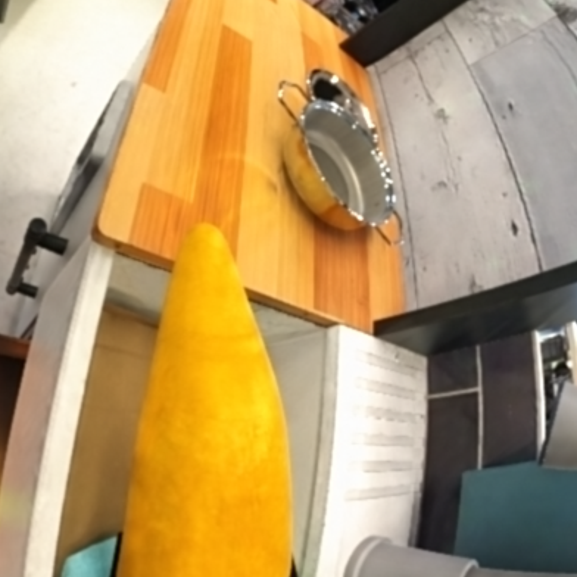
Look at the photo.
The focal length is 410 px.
The toy carrot at (206,499) sits 0.063 m from the camera.
The spot at pixel (119,328) has a depth from the camera of 0.240 m.
The range from the camera to the pot at (317,149) is 0.301 m.
The camera sees the spot at pixel (89,414) at a depth of 0.212 m.
The distance between the camera and the spot at pixel (253,114) comes out to 0.265 m.
The spot at pixel (563,274) has a depth from the camera of 0.199 m.
Of the spot at pixel (175,61) and the spot at pixel (295,337), the one farther from the camera is the spot at pixel (295,337).
